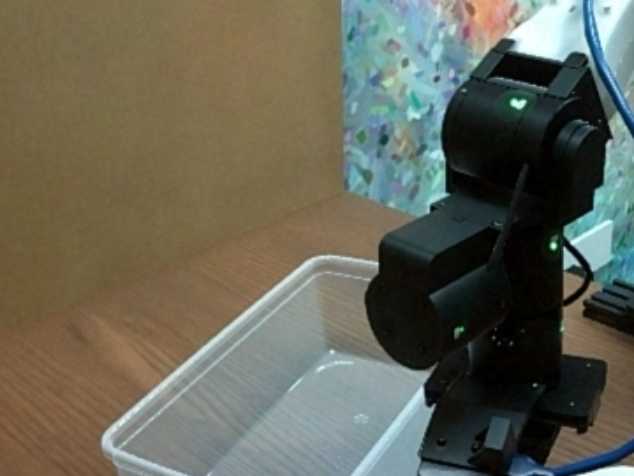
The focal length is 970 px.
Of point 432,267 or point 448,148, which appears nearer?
point 432,267

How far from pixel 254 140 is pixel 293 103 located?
6.9 centimetres

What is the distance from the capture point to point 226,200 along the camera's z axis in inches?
45.09

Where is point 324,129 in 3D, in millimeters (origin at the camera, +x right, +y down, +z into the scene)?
(10, -136, 1217)

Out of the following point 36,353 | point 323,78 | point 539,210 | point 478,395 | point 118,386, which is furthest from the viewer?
point 323,78

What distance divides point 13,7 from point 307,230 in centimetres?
42.9

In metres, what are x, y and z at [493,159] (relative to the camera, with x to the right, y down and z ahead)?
(0.095, -0.042, 0.513)

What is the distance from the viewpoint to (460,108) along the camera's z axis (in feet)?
1.73

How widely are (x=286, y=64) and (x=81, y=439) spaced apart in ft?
1.68

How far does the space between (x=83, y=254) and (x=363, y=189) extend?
42.5 centimetres

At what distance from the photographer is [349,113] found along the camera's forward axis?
1256 millimetres

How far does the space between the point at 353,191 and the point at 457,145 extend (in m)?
0.77

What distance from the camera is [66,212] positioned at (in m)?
1.01

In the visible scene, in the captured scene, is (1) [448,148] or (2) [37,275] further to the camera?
(2) [37,275]

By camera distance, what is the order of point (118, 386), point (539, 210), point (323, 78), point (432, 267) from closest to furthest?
point (432, 267) < point (539, 210) < point (118, 386) < point (323, 78)

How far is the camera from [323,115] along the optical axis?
1.21 metres

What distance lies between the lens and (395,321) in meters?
0.51

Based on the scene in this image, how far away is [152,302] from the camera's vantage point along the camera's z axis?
1038 millimetres

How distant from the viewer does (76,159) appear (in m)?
0.99

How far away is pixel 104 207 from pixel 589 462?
0.66 meters

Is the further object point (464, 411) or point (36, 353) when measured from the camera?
point (36, 353)

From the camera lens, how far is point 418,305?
19.39 inches

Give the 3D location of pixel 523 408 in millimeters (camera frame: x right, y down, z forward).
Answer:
(117, 96, 540)
